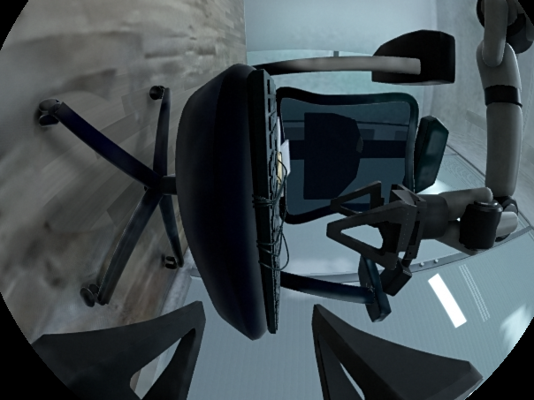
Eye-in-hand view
gripper to the office chair seen at (212, 188) move?? left right up down fwd back Answer: That's 39 millimetres to the left, 52 millimetres up and 75 millimetres forward.
relative position of the surface at (465, 210) wrt fingertips in gripper coords Answer: 228 millimetres to the right, 20 millimetres up and 79 millimetres forward to get there.
Looking at this frame, should the TCP go left to align with the surface at (243, 291)? Answer: yes
